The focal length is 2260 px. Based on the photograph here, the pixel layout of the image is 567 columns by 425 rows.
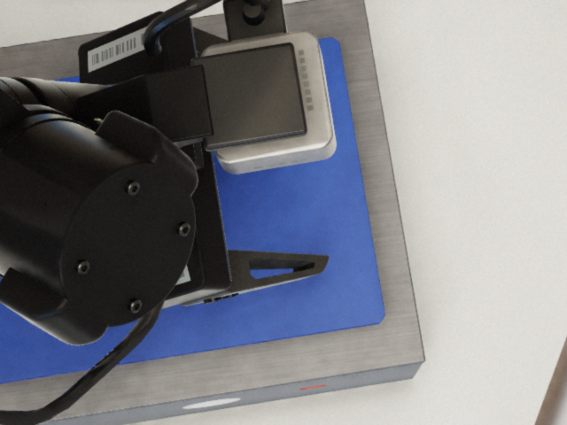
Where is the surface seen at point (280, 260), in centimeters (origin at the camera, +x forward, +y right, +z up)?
(89.2, -0.1, -1.9)

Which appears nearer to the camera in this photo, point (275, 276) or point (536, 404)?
point (275, 276)

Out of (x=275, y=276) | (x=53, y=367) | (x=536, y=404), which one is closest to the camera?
(x=275, y=276)

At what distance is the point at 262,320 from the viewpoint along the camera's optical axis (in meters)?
0.956

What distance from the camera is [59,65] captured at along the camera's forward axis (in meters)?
0.978

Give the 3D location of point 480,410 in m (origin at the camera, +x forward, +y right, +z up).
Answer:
(1.030, 0.090, -0.090)

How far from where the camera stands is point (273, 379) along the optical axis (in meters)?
0.956

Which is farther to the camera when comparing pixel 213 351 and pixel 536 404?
pixel 536 404

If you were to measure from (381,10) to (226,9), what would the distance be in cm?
27.5

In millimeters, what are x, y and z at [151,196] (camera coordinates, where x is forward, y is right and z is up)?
(732, -43, 5)

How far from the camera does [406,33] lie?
105.9 centimetres

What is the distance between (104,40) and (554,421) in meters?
0.303

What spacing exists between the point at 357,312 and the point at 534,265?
0.121 meters

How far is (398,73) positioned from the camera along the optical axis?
1056 millimetres

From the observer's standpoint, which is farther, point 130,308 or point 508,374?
point 508,374

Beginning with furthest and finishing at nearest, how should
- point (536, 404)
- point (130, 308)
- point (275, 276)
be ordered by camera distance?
point (536, 404), point (275, 276), point (130, 308)

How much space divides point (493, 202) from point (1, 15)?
246mm

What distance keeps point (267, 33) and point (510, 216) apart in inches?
11.15

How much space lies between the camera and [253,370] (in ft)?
3.137

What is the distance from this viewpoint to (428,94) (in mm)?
1055

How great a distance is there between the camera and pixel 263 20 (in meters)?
0.794

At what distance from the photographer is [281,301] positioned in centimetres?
95.7
